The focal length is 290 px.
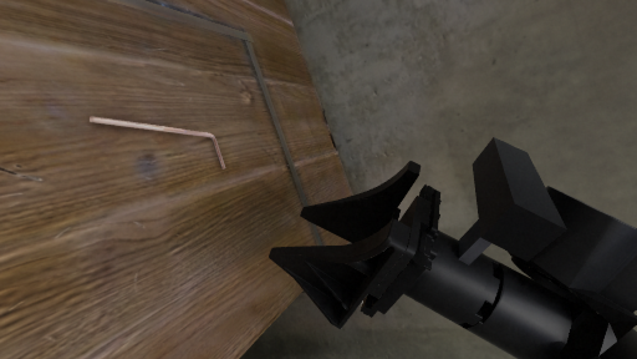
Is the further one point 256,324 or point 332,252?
point 256,324

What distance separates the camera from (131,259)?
28.9 cm

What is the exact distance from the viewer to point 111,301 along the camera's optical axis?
26.6cm

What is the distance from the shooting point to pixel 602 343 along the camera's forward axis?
0.174 metres

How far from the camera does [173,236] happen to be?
0.331 meters

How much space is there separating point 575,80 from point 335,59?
482 mm

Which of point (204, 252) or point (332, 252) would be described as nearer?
point (332, 252)

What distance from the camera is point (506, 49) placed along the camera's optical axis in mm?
561

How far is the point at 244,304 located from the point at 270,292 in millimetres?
52

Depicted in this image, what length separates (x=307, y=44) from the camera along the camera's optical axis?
2.439 ft

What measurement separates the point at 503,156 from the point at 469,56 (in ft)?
1.672

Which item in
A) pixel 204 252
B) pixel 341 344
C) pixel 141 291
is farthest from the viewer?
pixel 341 344

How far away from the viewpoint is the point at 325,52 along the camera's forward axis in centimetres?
72.7

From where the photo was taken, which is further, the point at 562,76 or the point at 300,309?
the point at 300,309

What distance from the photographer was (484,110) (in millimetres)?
597

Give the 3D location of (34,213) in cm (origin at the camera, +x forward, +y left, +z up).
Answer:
(23.8, 23.4, -2.8)

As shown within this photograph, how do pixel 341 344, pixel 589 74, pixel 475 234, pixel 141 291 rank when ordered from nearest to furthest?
pixel 475 234 → pixel 141 291 → pixel 589 74 → pixel 341 344

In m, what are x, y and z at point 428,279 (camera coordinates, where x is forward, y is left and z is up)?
(0.201, -0.076, -0.070)

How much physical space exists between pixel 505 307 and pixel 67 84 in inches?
16.59

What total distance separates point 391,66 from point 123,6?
0.511m

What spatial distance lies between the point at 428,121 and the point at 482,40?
18.2 centimetres

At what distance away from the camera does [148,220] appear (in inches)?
12.32

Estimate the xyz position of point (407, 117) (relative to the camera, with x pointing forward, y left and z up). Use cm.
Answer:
(66.8, -20.6, 14.2)
